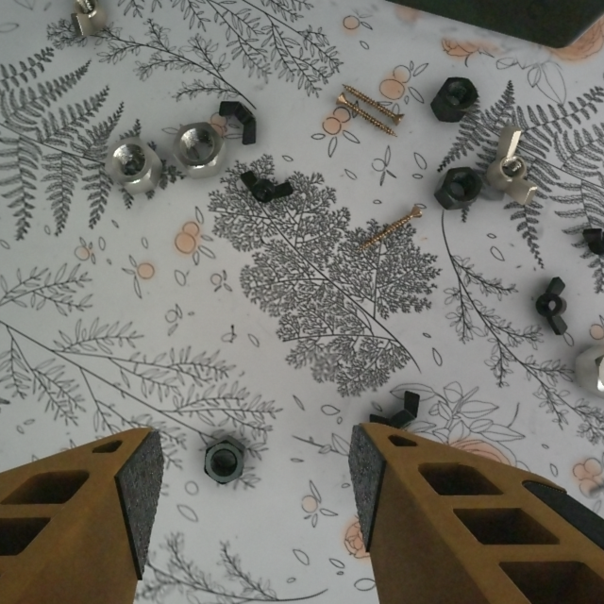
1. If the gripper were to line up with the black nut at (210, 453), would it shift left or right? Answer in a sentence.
Relative to the end effector, the black nut at (210, 453) falls on the left.
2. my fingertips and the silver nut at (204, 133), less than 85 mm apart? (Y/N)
N.
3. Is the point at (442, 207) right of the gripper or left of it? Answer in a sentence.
To center on the point at (442, 207), the arm must translate right.
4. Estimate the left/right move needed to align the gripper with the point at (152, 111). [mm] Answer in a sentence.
The sideways correction needed to align the end effector with the point at (152, 111) is 54 mm to the left.
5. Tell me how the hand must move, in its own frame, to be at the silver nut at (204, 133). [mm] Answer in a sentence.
The gripper should go 25 mm to the left, 66 mm up and 132 mm forward.
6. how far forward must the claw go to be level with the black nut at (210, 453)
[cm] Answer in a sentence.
The black nut at (210, 453) lies ahead of the gripper tips, along the gripper axis, by 5.2 cm.
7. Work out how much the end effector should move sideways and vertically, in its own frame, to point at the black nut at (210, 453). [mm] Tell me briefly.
Go 21 mm to the left and 62 mm down.
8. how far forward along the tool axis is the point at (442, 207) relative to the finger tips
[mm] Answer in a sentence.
Moving straight along its axis, the tool tip reaches the level of the point at (442, 207) after 119 mm.
